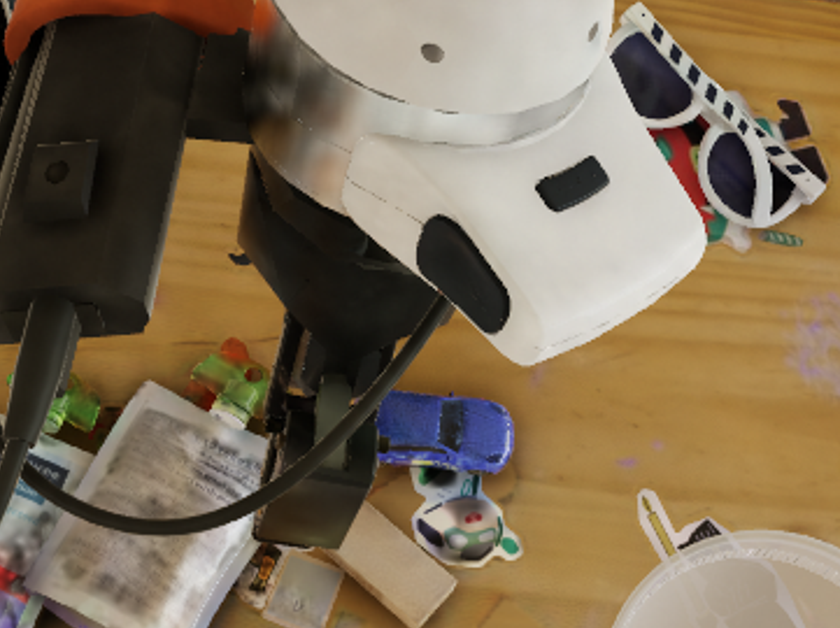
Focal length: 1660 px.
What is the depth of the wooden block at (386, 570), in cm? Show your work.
Actual size ≈ 2.6 cm
Edges: (370, 590), (412, 542)
Size in pixels = √((412 - 370)² + (590 - 542)²) = 64 px
Distance = focal length · actual size / size in pixels = 1660 · 2.6 / 64 = 67.4 cm
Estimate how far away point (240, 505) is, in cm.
41.9
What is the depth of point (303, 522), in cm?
50.6
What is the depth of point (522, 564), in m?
0.70
